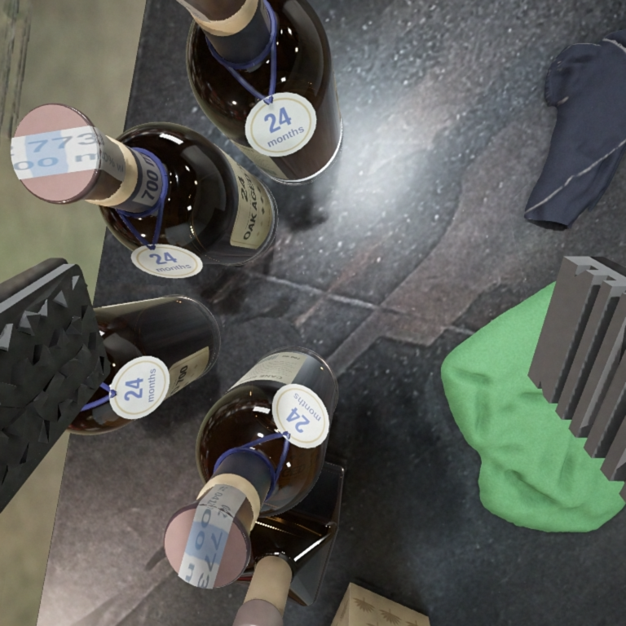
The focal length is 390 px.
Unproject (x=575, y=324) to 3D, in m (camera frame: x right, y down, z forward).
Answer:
(0.041, 0.002, 0.061)

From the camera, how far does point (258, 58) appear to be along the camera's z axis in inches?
8.41

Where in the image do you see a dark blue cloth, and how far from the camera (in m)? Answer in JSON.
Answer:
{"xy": [574, 90], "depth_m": 0.341}

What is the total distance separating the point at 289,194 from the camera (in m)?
0.398

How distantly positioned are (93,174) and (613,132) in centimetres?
40.6

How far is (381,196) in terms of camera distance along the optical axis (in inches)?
15.24

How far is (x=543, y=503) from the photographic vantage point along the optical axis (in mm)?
390

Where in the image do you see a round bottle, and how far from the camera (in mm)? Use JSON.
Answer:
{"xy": [280, 63], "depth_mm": 221}

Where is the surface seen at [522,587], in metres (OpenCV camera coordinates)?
(0.221, 0.290, 0.416)

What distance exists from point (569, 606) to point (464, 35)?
58.0cm

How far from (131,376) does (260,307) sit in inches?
6.73

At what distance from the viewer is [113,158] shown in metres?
0.181

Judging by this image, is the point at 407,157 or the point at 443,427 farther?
the point at 443,427

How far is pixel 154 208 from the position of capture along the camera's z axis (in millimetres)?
231

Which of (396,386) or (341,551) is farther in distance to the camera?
(341,551)

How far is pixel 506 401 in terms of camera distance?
0.378 metres

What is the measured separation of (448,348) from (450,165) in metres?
0.178

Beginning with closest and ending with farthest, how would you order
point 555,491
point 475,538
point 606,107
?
1. point 606,107
2. point 555,491
3. point 475,538

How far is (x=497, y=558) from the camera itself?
16.37 inches
